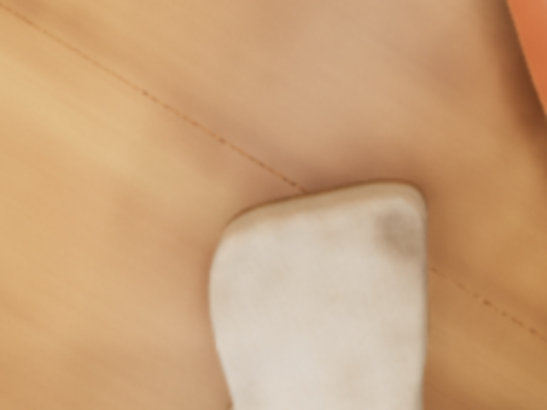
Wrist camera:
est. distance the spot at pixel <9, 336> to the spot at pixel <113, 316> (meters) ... 0.04
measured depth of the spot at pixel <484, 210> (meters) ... 0.23
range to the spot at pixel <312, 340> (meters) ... 0.22
